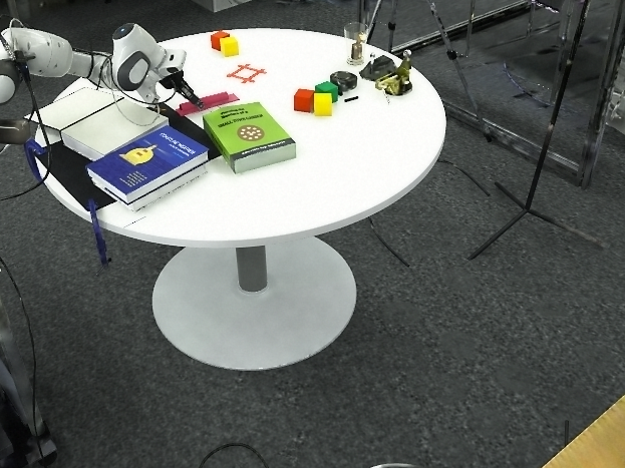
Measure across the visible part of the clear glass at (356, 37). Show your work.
Physical size: about 13.8 cm
Endpoints: (356, 22), (356, 65)
Size in pixels = 65 - 22 = 43 px
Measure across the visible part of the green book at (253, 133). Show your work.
Physical size: about 18.6 cm
Endpoints: (214, 144), (280, 127)
Size in pixels = sqrt((280 - 214)^2 + (144 - 127)^2) = 68 px
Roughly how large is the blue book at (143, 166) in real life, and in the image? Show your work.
Physical size: about 26.6 cm
Endpoints: (102, 187), (194, 141)
Size in pixels = sqrt((194 - 102)^2 + (187 - 141)^2) = 103 px
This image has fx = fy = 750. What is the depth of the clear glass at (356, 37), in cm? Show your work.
Distance from the camera = focal length * physical size / size in pixels = 750 * 13.8 / 43 = 240.7 cm
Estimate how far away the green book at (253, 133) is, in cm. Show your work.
Distance from the camera = focal length * physical size / size in pixels = 750 * 18.6 / 68 = 205.1 cm
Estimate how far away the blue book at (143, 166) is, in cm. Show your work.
Distance from the camera = focal length * physical size / size in pixels = 750 * 26.6 / 103 = 193.7 cm
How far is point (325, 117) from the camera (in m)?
2.164
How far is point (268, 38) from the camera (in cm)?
264.1
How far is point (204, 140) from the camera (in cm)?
210.1
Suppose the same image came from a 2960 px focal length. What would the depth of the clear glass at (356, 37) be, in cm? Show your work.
Distance from the camera = focal length * physical size / size in pixels = 2960 * 13.8 / 43 = 950.0 cm
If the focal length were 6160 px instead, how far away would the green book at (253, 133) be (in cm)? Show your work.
Distance from the camera = focal length * physical size / size in pixels = 6160 * 18.6 / 68 = 1684.9 cm
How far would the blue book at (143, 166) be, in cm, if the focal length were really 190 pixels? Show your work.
Distance from the camera = focal length * physical size / size in pixels = 190 * 26.6 / 103 = 49.1 cm
